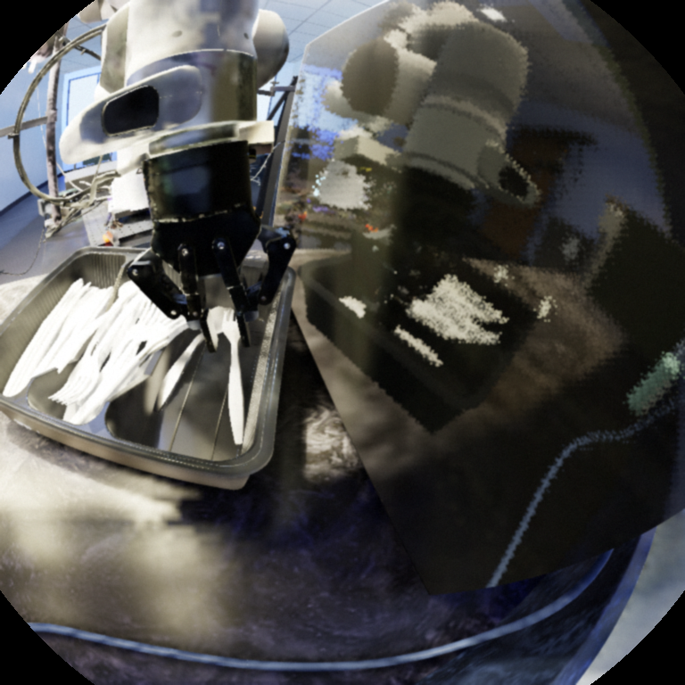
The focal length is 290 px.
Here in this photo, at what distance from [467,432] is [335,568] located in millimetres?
143

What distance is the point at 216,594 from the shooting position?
0.128 m

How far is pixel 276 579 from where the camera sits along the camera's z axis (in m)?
0.148

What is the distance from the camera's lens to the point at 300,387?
0.281 m

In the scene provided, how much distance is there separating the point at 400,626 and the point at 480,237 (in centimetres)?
24.3

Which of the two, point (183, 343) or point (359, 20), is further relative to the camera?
point (183, 343)

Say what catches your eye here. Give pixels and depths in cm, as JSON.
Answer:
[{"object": "plastic utensil", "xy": [125, 293], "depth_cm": 25.1}, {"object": "fork", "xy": [237, 409], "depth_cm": 23.0}]

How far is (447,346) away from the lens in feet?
0.400

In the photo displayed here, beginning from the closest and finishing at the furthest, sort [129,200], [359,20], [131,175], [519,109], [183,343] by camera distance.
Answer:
[519,109] → [359,20] → [183,343] → [131,175] → [129,200]

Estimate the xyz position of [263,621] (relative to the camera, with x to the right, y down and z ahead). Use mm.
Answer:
(-51, 181, 123)

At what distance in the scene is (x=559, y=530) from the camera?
69 mm

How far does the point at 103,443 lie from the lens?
12.2cm

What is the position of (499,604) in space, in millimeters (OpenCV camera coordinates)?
(130, 216, 145)

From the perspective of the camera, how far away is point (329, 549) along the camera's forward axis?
0.173m

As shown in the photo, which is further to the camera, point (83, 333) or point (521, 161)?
point (83, 333)

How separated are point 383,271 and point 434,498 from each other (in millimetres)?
128

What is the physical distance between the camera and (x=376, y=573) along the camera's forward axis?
0.539 ft

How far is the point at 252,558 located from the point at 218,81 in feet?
0.962
